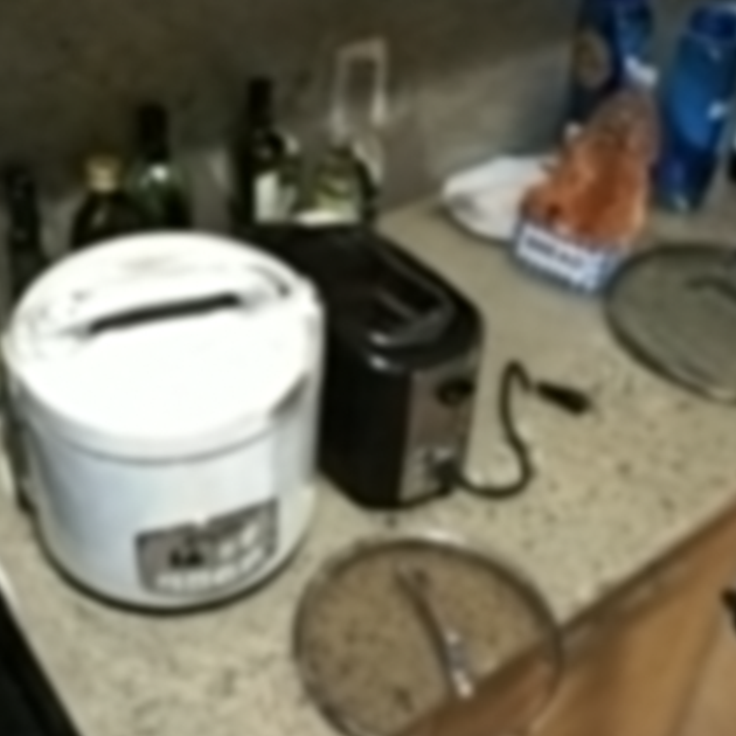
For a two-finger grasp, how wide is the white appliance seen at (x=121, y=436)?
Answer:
roughly 10.1 in
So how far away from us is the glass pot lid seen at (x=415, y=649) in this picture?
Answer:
roughly 35.1 in
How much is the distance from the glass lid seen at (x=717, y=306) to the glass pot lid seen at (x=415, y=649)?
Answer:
roughly 24.4 in
